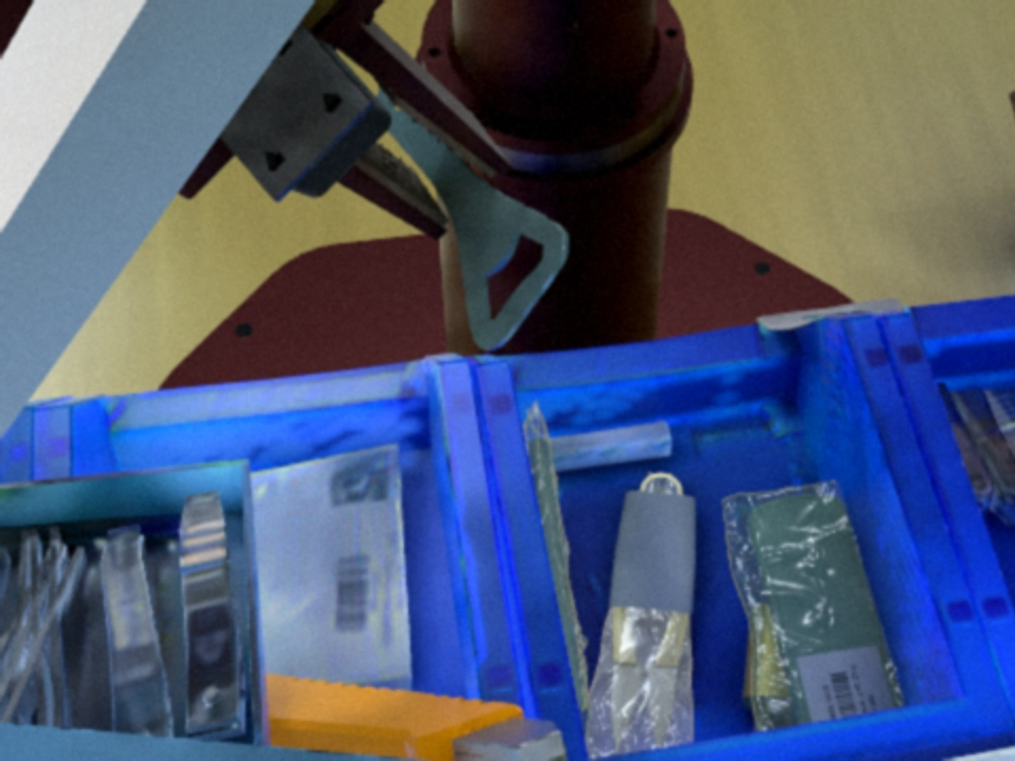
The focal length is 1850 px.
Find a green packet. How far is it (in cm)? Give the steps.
Pixel: (804, 628)
Opposite edges: (746, 613), (871, 592)
Size in pixels = sqrt((871 - 746)^2 + (613 - 592)^2) = 127 px
Actual size: about 3.9 cm
Distance from the camera = focal length * actual size / size in pixels = 1850 * 3.9 / 127 = 56.8 cm
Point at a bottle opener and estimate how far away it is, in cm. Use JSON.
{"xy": [470, 210], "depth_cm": 44.0}
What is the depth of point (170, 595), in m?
0.475
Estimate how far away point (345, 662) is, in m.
0.552
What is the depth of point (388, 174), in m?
0.426
